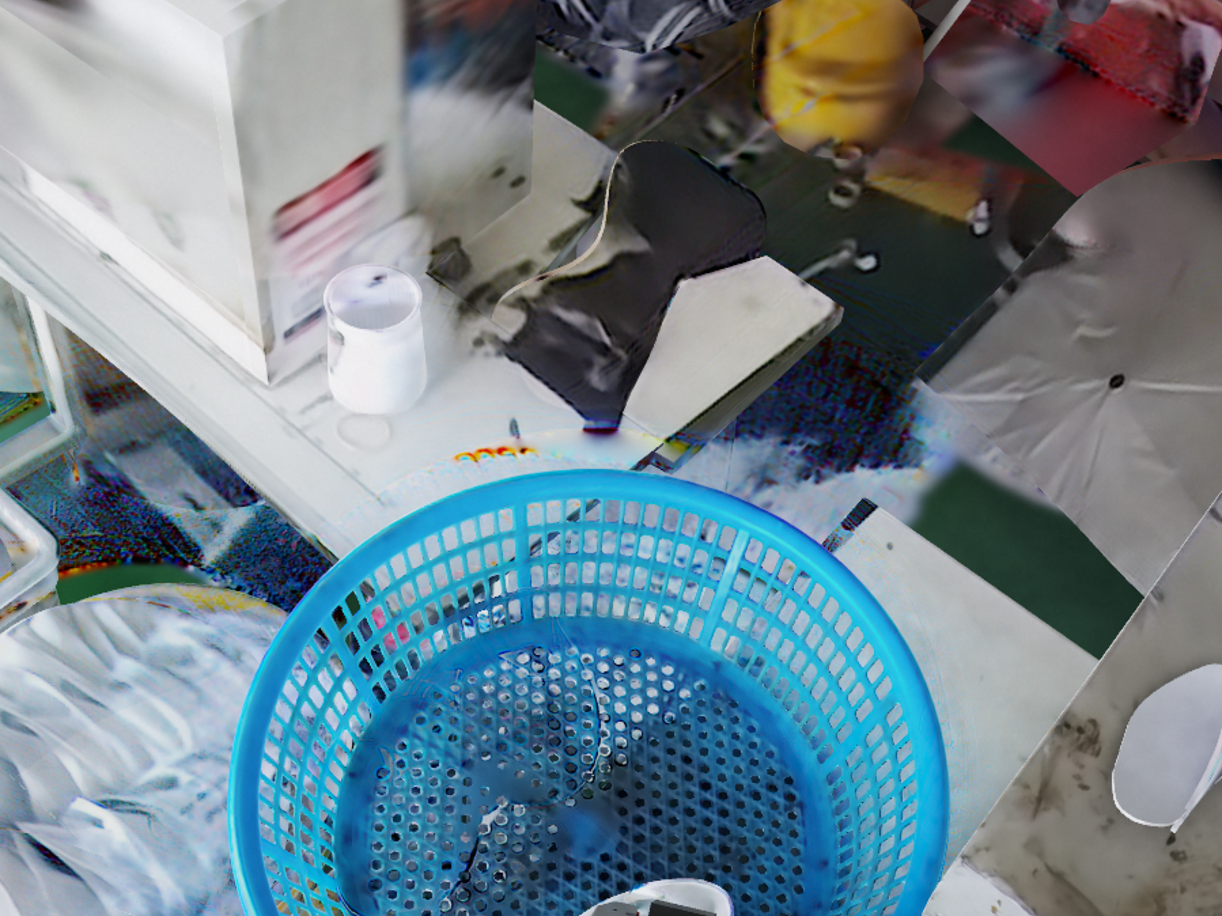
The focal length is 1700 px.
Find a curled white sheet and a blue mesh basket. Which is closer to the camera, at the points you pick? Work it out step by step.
Curled white sheet: at (1202, 707), depth ~ 103.4 cm
Blue mesh basket: at (586, 818), depth ~ 137.3 cm
Comparison: 103.4 < 137.3
Closer: curled white sheet
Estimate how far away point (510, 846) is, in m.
1.355
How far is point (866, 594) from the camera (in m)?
1.377
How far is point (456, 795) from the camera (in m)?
1.378
